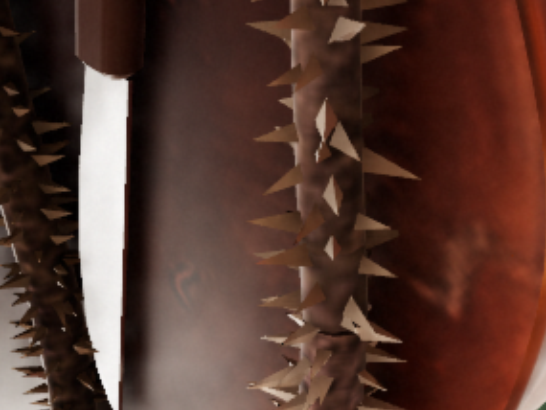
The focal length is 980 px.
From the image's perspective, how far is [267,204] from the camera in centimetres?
22.6

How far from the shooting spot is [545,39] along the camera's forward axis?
16.6cm

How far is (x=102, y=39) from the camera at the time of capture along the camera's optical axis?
0.740 ft

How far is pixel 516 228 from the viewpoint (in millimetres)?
180

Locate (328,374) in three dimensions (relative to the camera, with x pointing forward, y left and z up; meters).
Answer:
(0.206, -0.012, -0.036)

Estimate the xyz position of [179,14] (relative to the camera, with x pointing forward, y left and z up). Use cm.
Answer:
(22.3, 2.1, 4.3)

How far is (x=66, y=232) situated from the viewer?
28.2cm

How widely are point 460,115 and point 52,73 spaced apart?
13.0cm

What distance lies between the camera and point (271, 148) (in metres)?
0.218

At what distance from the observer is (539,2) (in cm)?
16.5

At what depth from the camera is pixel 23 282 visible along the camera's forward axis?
282 millimetres

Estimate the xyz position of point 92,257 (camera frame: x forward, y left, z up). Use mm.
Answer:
(275, 50, -15)

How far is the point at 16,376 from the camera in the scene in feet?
1.172
